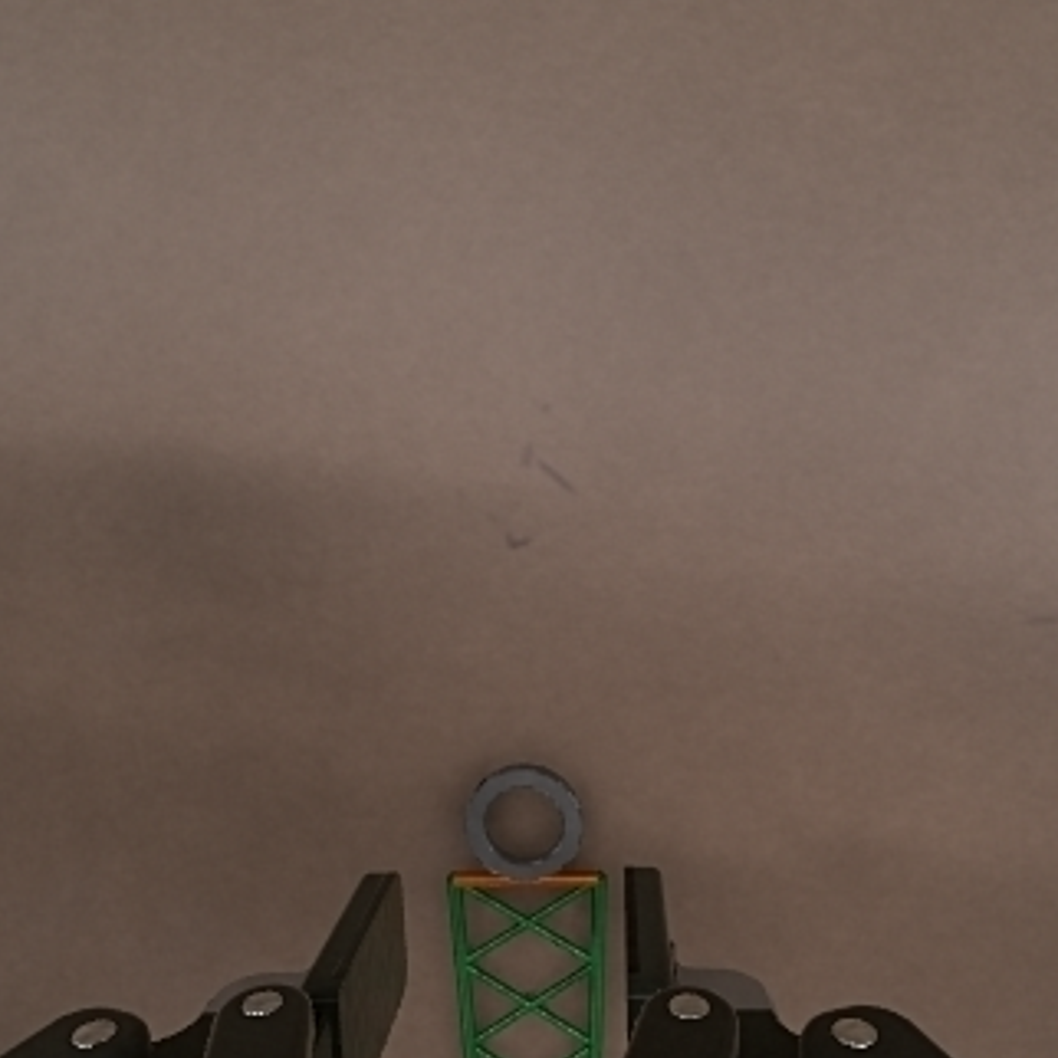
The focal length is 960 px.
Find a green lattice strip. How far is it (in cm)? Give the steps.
Position in the image: (514, 869)
Endpoints: (456, 997), (604, 997)
Span in pixels = 604 − 456 = 148 px
Real span ≈ 3.5 cm
Depth = focal length × real span ÷ span in pixels = 960 × 3.5 ÷ 148 = 22.7 cm
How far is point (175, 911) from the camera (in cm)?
23.1
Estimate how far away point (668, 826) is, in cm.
22.2
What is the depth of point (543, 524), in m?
0.213
